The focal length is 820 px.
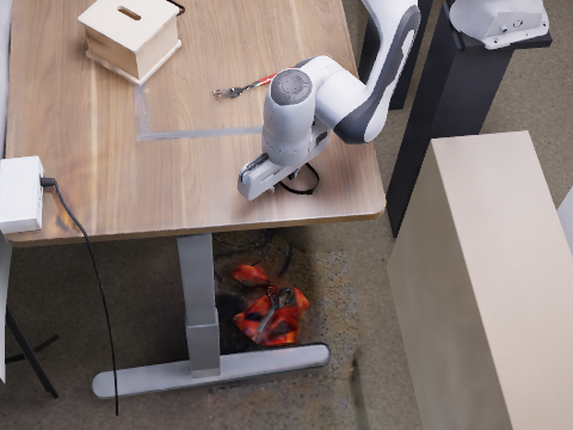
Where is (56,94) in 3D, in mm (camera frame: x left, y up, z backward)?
(476, 248, -1701)

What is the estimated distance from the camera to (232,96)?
5.657 ft

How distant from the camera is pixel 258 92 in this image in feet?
5.686

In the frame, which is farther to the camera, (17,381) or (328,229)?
(328,229)

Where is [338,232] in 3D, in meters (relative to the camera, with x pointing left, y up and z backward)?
(-0.163, -0.054, -2.576)

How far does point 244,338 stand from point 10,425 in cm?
67.6

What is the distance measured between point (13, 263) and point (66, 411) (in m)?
0.498

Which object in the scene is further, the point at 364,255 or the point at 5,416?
the point at 364,255

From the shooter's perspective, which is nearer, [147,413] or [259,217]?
[259,217]

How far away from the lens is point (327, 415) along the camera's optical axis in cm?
227.4

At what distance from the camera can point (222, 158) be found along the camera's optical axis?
1.642 meters

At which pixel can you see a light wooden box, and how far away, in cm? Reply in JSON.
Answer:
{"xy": [143, 42], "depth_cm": 164.0}

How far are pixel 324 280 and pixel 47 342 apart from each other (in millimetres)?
824

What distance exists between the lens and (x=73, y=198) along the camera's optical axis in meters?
1.575

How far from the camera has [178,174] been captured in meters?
1.616

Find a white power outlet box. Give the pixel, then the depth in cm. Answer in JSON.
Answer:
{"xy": [19, 173], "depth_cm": 154.3}

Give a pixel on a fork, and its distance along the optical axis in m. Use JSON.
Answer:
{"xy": [267, 79], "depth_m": 1.740}

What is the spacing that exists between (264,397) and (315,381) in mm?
152

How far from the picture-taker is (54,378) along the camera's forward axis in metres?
2.287

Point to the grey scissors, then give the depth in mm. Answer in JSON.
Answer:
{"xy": [272, 309], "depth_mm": 2371}

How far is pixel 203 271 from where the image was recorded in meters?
1.734
